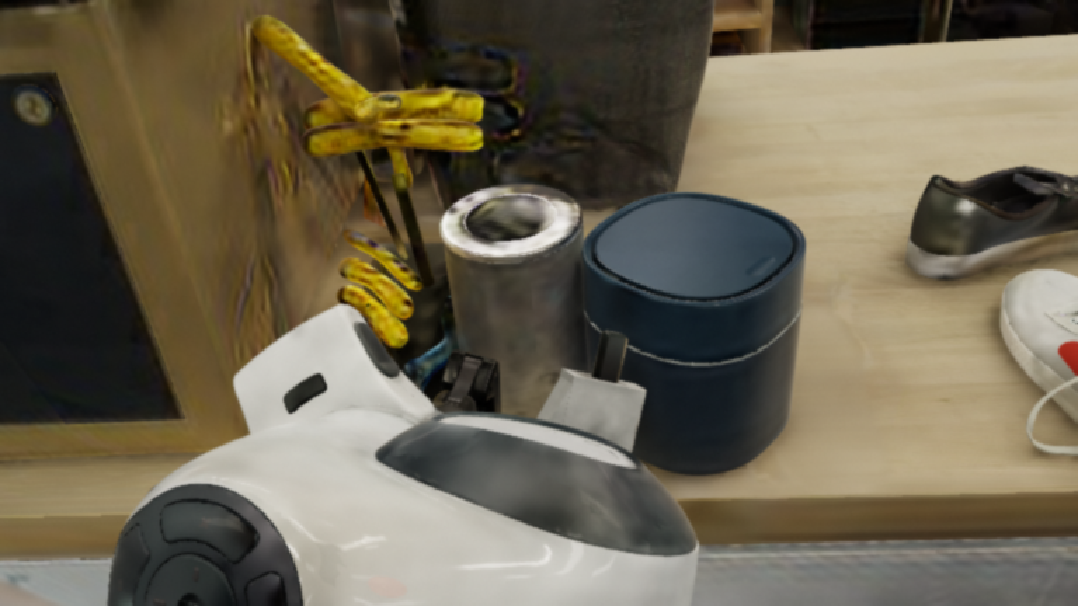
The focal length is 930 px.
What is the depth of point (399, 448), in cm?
30.4
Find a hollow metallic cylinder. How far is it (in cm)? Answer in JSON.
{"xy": [493, 234], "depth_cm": 59.3}
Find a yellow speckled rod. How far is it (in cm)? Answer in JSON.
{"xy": [354, 94], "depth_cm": 65.1}
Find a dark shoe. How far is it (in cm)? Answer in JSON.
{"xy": [1040, 226], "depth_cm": 76.9}
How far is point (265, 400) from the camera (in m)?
0.414
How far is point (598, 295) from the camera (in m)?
0.583
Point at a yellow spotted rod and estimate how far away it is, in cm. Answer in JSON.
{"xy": [323, 145], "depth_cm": 66.5}
